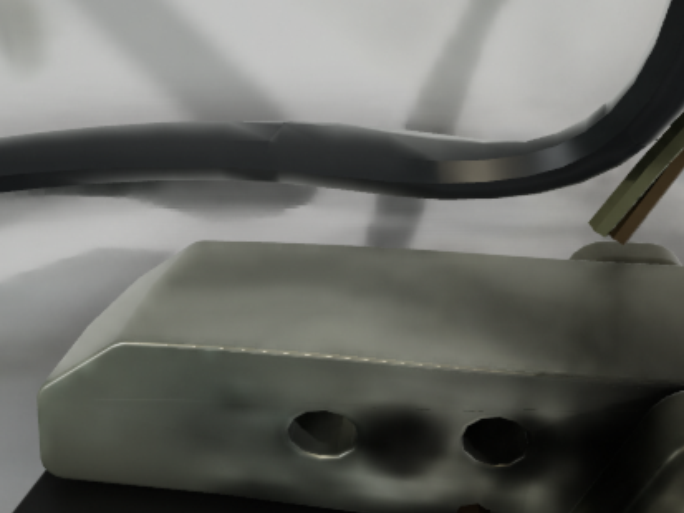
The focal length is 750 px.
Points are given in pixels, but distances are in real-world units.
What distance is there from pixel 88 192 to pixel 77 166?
0.015 metres

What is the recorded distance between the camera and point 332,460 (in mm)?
63

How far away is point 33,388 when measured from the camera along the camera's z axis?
0.099m

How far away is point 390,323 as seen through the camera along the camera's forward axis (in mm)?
62

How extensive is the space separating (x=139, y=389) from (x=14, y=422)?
1.81 inches

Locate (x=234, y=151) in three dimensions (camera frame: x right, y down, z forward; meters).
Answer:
(-0.010, -0.010, 0.074)

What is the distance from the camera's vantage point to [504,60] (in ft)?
0.276

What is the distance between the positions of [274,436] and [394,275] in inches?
0.71

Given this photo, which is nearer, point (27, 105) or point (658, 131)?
point (658, 131)

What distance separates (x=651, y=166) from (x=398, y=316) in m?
0.028

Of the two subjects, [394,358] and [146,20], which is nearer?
[394,358]

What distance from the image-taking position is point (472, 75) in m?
0.085

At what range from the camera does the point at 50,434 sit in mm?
67

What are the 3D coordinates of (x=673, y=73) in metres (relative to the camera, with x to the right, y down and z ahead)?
(0.025, -0.014, 0.053)

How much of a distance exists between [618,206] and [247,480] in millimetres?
42

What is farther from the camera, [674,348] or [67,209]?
[67,209]

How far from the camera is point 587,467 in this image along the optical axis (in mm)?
58

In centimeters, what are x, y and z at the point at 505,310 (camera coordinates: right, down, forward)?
(1.4, 0.5, 6.4)

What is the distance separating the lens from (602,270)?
71 mm

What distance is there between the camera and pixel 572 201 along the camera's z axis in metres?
0.091

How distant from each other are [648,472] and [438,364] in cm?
1.7
